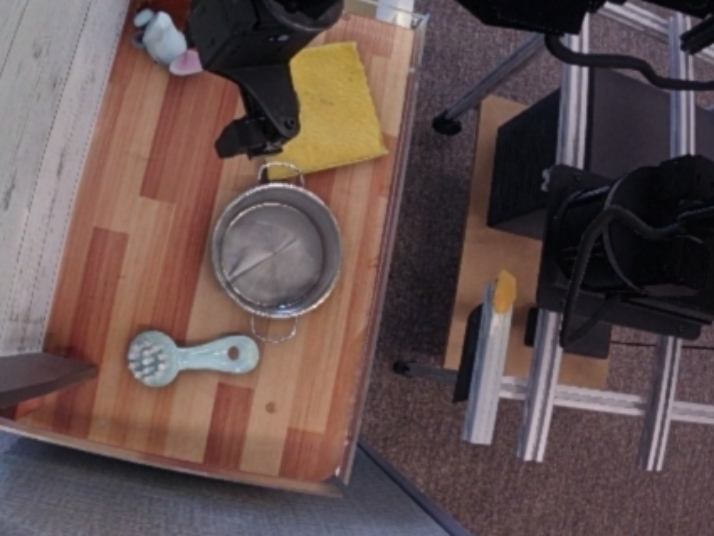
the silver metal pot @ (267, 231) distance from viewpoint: 494 mm.
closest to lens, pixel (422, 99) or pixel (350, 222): Pixel (350, 222).
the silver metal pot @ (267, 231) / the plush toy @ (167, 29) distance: 175 mm.
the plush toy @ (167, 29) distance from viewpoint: 457 mm.
